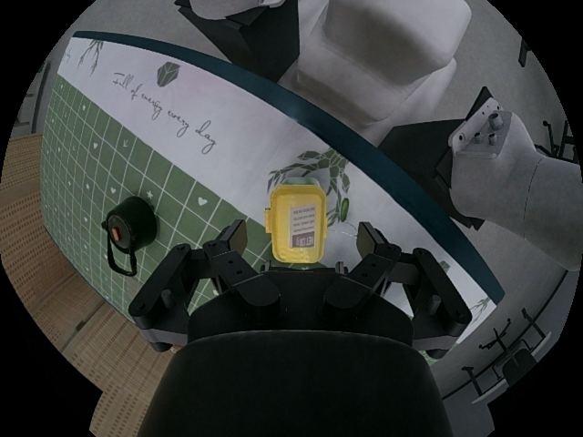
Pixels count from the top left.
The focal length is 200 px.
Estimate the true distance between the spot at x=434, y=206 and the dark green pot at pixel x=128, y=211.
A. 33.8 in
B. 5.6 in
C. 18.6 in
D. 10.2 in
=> C.
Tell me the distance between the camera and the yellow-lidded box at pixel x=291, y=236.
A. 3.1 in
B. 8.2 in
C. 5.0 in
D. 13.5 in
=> B.
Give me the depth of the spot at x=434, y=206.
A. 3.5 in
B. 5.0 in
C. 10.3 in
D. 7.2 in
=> C.
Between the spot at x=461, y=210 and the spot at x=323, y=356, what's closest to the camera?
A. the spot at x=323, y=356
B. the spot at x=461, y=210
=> A.
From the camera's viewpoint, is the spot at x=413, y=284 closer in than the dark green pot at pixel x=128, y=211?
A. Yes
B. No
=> A.
